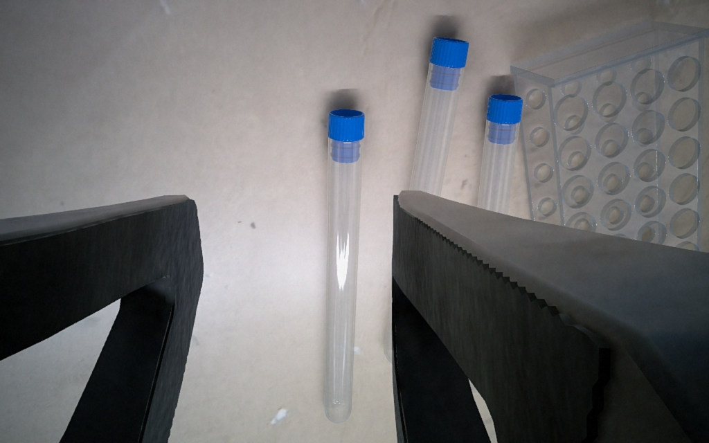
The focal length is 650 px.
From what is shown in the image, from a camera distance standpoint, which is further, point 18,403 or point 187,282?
point 18,403

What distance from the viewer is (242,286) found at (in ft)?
0.98

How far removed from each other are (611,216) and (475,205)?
0.08m

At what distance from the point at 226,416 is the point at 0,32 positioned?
0.20 m

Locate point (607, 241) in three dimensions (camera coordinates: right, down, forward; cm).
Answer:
(1.7, 0.1, 4.3)

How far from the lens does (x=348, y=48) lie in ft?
0.89

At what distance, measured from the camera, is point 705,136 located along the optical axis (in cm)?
34.4

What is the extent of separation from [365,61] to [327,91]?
0.066 ft

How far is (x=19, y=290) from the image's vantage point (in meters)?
0.05

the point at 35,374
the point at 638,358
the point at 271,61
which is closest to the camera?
the point at 638,358

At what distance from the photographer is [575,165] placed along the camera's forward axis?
0.33 metres

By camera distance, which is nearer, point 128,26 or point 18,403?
point 128,26

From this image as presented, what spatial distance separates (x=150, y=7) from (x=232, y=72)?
0.04 m

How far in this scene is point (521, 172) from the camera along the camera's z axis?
0.32 meters

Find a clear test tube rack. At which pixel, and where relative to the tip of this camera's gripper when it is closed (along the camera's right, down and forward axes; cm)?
(584, 94), offset (10.5, -5.7, 18.0)

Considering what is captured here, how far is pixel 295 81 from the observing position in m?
0.27

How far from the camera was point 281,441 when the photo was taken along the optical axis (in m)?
0.34

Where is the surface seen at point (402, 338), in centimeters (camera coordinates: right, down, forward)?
(0.6, 1.4, 7.9)
